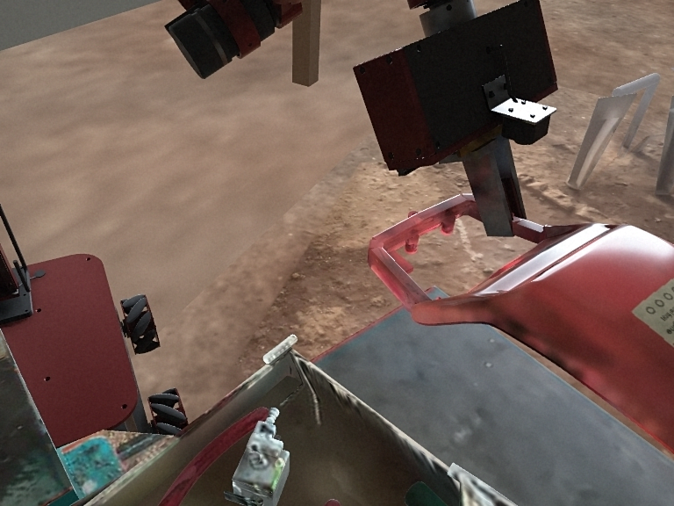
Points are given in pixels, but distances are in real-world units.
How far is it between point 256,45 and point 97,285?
3.314 ft

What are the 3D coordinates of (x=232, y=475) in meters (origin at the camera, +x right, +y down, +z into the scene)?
(-0.072, 0.152, 0.359)

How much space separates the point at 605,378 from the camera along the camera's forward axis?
24.9cm

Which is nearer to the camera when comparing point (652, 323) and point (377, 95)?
point (652, 323)

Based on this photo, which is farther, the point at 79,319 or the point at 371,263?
the point at 79,319

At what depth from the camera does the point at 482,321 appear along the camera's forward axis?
29.2 centimetres

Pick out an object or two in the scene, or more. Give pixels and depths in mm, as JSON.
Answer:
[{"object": "red curved cover", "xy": [598, 297], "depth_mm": 261}, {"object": "red handled pliers", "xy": [261, 415], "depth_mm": 385}]

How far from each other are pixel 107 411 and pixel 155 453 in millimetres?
890

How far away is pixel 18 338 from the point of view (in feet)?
4.09

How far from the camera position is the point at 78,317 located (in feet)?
4.29

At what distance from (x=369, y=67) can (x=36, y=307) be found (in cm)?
128.8

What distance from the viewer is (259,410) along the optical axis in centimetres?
38.7

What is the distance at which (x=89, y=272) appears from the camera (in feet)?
4.70

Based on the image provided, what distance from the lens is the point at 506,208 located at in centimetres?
39.5

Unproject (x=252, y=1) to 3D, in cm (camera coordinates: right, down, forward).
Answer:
(-9.4, -27.8, 58.2)

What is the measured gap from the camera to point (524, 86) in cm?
38.7

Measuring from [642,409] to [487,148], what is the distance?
0.20 m

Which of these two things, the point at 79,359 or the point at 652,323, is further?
the point at 79,359
